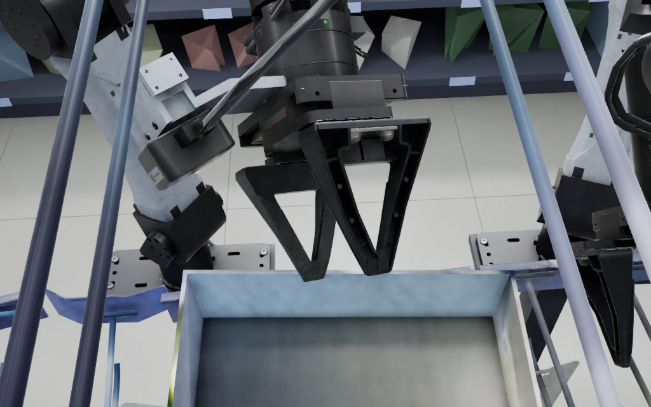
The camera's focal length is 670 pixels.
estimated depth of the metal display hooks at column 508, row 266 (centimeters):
53
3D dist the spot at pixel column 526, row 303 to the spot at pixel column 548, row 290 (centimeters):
6
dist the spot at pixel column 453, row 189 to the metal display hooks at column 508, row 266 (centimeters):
169
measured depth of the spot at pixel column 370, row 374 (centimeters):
48
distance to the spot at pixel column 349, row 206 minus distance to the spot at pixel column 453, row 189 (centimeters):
-185
